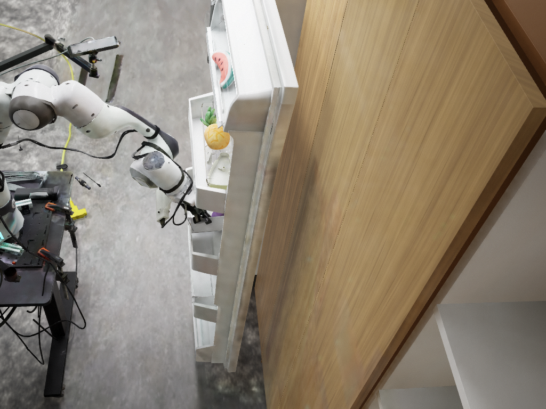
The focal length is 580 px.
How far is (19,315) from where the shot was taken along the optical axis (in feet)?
8.857

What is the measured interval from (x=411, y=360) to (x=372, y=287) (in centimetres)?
15.2

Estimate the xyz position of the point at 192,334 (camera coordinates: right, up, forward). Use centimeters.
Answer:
(-38.1, -61.7, 273.9)

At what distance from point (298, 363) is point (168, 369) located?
3.404ft

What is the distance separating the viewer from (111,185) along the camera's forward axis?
326.1 centimetres

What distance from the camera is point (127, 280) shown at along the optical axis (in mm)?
2882

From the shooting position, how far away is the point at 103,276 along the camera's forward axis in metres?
2.883

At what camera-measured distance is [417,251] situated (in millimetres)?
886

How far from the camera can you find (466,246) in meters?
1.386

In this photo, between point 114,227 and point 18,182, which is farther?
point 114,227

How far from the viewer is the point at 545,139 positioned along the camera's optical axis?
0.650m

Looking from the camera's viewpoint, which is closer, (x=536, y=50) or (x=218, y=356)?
(x=536, y=50)

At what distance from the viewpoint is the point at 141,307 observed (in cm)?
279.9

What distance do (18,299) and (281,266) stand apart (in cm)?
88.9

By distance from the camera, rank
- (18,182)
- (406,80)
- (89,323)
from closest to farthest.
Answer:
(406,80)
(18,182)
(89,323)

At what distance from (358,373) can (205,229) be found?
0.968 m

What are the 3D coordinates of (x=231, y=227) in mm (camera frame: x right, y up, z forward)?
(-125, -70, 1743)
